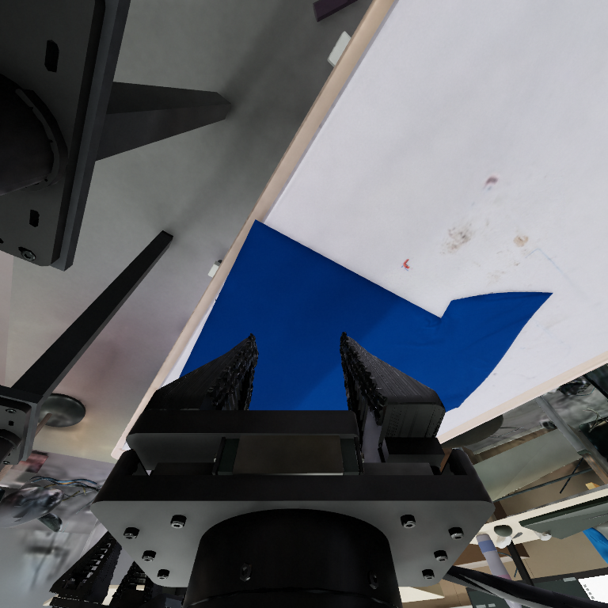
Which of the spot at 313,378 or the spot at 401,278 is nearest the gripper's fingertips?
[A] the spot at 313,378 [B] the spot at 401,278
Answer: B
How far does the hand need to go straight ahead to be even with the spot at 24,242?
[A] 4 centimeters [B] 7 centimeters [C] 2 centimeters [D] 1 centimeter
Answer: B
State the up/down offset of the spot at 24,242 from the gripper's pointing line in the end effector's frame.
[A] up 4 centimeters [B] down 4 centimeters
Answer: A
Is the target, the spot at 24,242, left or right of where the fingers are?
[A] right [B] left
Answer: B
